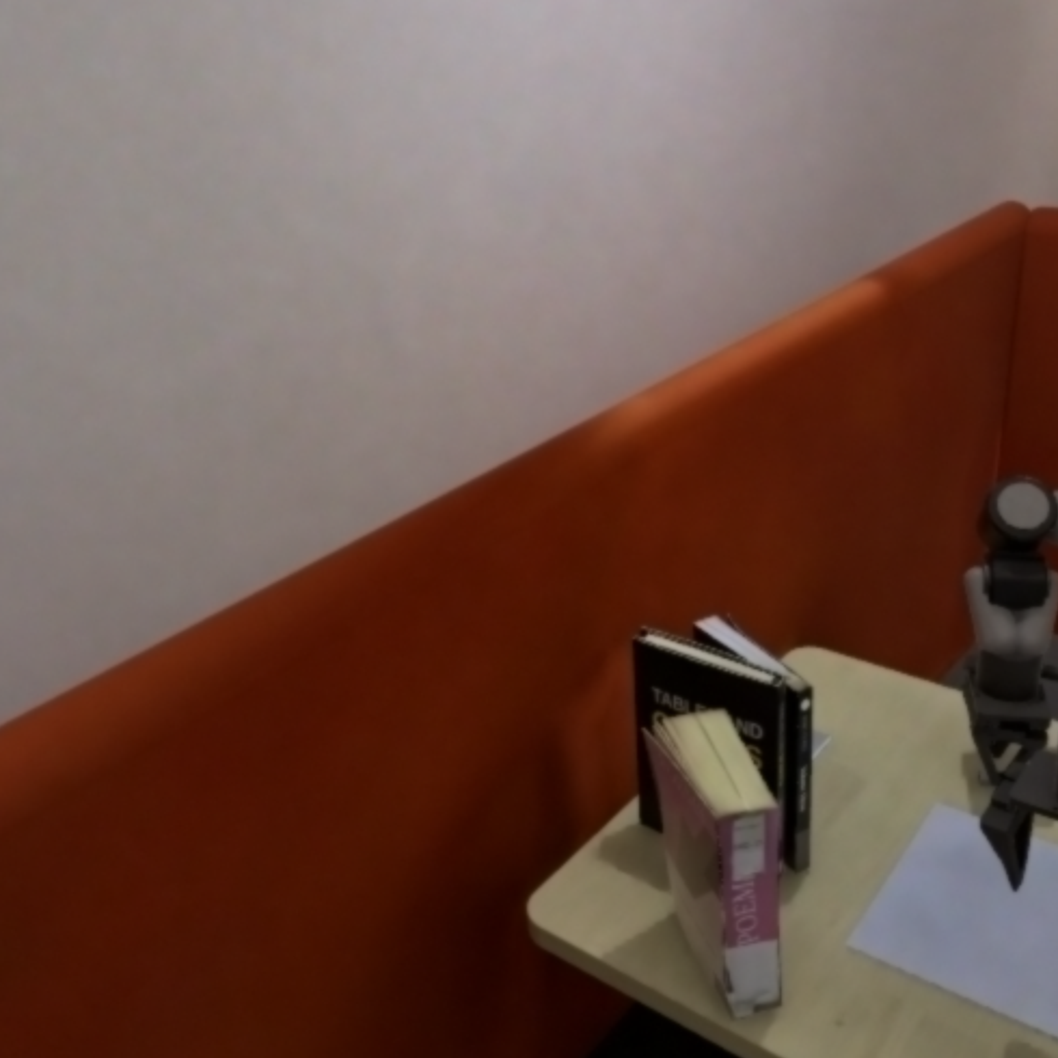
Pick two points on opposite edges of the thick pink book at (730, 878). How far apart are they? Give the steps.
True span: about 23.7 cm
Endpoints: (700, 712), (755, 1014)
Span in the image = sqrt((755 - 700)^2 + (1014 - 712)^2) = 307 px
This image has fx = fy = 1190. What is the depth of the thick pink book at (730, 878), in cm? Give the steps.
Depth = focal length * true span / span in the image = 1190 * 23.7 / 307 = 91.9 cm
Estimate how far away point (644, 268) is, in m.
1.425
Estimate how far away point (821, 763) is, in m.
1.222
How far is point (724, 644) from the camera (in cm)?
107.2
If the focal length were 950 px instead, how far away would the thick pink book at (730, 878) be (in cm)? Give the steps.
Depth = focal length * true span / span in the image = 950 * 23.7 / 307 = 73.3 cm
